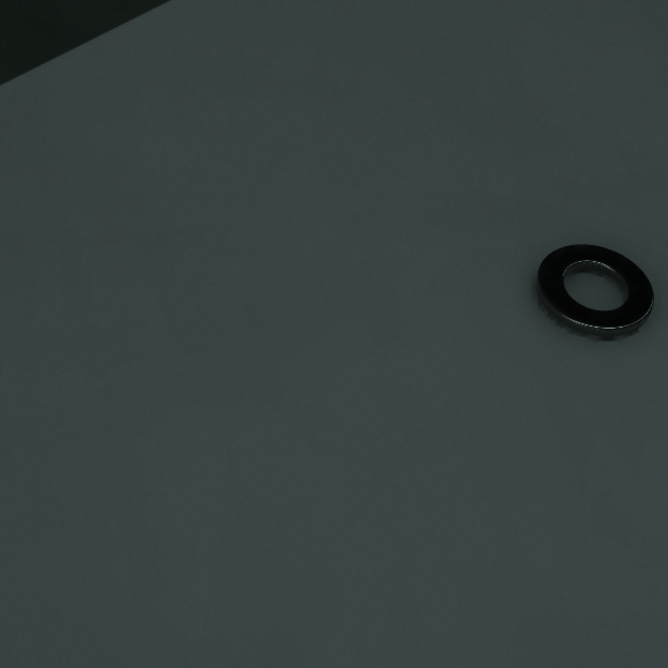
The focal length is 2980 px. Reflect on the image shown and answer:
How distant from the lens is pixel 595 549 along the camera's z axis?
1.489ft

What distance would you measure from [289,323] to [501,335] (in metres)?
0.035

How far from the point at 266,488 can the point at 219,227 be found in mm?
56

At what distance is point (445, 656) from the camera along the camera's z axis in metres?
0.434

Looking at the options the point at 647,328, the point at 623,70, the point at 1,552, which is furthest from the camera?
the point at 623,70

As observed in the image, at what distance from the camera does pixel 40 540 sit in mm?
434

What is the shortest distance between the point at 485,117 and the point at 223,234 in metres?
0.059

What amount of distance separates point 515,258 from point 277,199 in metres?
0.041

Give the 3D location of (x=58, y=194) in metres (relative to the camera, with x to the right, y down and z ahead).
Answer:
(-0.045, -0.023, 0.485)

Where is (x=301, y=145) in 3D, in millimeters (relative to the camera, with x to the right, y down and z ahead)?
(-6, -32, 505)

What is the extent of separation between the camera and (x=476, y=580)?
445 millimetres

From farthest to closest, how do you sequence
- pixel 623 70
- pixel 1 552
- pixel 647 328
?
pixel 623 70 → pixel 647 328 → pixel 1 552

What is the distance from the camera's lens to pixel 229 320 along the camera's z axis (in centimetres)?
47.2

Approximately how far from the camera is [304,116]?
1.673 feet

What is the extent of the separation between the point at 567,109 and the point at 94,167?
8.8 centimetres

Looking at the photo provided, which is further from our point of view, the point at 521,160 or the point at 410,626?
the point at 521,160

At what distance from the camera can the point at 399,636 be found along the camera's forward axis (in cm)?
43.5

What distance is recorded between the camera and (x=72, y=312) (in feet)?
1.533

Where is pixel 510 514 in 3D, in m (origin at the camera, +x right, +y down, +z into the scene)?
(0.027, 0.028, 0.455)

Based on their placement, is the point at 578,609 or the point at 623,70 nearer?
the point at 578,609

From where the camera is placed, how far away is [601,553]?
1.487ft

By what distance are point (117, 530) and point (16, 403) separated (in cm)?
2.8

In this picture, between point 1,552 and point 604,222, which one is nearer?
point 1,552
